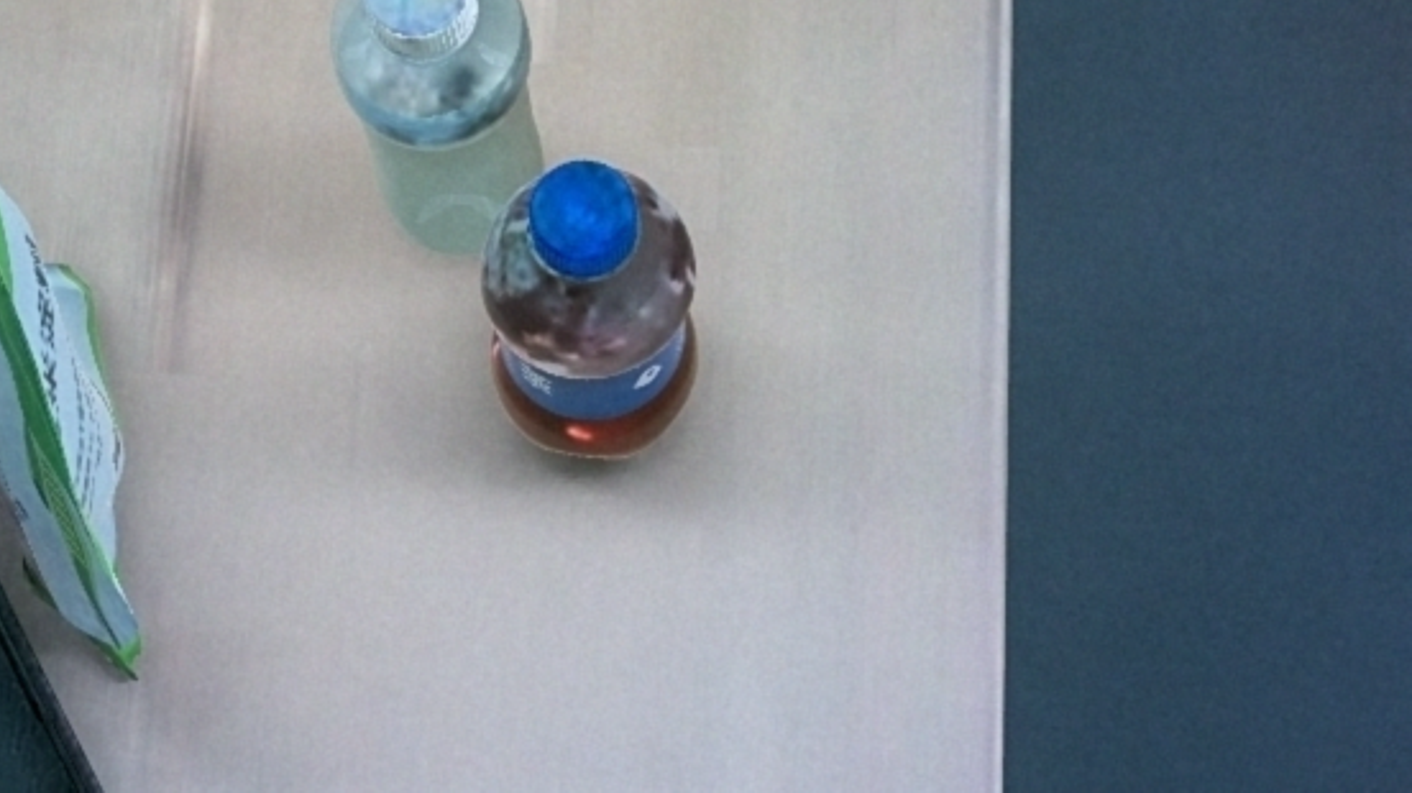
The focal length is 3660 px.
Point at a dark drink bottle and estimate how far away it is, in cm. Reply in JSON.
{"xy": [548, 361], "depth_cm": 105.3}
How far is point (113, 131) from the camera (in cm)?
120.7
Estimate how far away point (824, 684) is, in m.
1.12
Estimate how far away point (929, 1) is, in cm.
119.6
